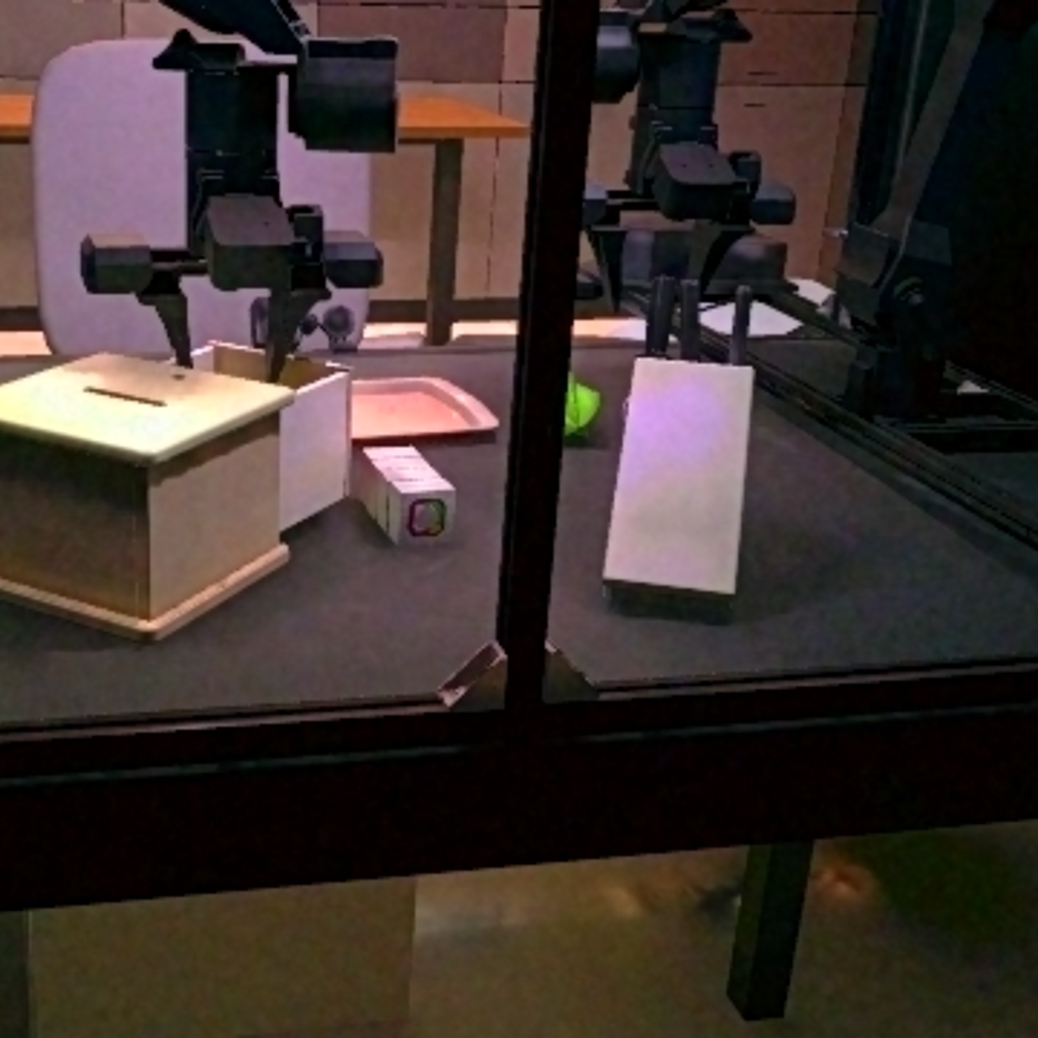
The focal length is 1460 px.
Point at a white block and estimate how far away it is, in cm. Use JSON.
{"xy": [690, 508], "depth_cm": 85.4}
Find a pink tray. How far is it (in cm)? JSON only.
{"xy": [416, 416], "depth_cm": 121.1}
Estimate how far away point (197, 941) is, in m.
1.558
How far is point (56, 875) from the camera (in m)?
0.725
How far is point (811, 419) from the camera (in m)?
1.243
